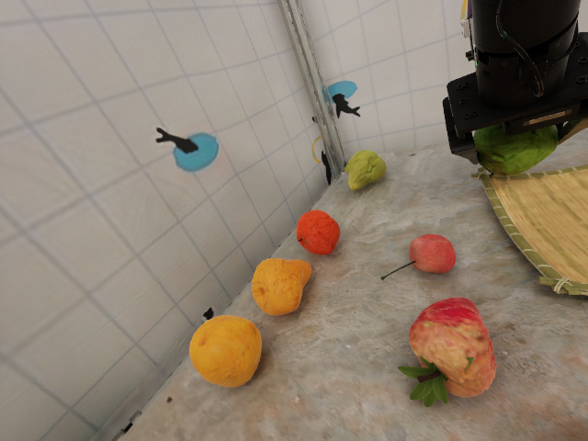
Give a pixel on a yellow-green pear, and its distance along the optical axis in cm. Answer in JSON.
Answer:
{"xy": [363, 161], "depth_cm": 50.8}

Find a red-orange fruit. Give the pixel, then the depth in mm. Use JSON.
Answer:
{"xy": [324, 231], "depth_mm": 369}

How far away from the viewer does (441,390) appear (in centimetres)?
18.3

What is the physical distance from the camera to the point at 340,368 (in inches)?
9.55

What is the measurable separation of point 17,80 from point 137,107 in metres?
0.108

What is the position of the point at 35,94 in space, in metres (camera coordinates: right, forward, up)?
(-0.258, 0.270, 0.126)

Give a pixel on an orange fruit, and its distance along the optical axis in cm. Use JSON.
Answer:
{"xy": [219, 347], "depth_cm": 23.7}

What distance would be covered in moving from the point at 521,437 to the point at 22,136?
0.465m

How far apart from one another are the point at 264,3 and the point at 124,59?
0.336 metres

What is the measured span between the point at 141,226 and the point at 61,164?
104 mm

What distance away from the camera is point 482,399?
7.37 inches

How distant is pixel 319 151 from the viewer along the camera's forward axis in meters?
0.682

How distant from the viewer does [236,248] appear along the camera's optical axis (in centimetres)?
46.8

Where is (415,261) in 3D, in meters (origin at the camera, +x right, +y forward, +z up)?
(0.131, 0.290, -0.044)

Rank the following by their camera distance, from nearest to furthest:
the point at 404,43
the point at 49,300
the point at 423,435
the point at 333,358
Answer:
the point at 423,435, the point at 333,358, the point at 49,300, the point at 404,43

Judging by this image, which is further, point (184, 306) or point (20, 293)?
point (184, 306)

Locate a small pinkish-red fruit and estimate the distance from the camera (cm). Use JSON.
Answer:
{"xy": [440, 254], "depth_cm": 27.2}

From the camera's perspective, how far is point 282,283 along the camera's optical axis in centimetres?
30.0

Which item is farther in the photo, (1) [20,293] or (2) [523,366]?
(1) [20,293]

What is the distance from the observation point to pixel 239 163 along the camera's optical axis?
0.476 meters

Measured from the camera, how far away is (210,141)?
43.0cm
